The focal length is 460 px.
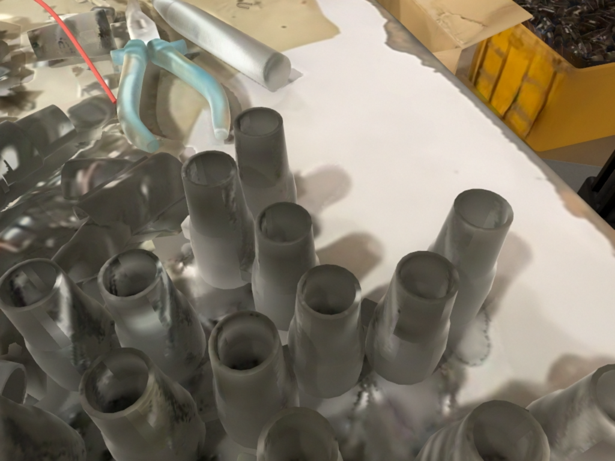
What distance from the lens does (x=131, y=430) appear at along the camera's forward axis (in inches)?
4.13

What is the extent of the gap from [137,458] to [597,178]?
99.0 cm

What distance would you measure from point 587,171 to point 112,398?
1185mm

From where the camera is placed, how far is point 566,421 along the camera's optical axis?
109mm

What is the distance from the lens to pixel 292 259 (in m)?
0.134

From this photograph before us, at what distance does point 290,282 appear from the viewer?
0.465 ft

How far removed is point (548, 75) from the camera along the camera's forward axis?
127.6cm

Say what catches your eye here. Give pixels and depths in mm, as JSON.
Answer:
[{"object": "pliers", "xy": [137, 62], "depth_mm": 246}, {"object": "standing fitting", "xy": [417, 300], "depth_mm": 117}]

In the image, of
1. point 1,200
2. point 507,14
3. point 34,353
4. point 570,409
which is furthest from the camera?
point 507,14

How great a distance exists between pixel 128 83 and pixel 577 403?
0.746 feet

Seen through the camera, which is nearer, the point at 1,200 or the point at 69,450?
the point at 69,450

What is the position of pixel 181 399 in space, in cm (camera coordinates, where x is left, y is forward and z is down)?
(3.3, 12.2, 4.5)

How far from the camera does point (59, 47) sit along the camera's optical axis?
256 millimetres

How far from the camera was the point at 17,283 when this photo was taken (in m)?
0.126

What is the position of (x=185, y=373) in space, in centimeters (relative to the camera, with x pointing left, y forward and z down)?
(3.9, 14.9, 4.6)

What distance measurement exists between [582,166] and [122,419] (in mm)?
1202

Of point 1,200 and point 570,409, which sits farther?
point 1,200

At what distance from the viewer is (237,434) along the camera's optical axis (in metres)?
0.128
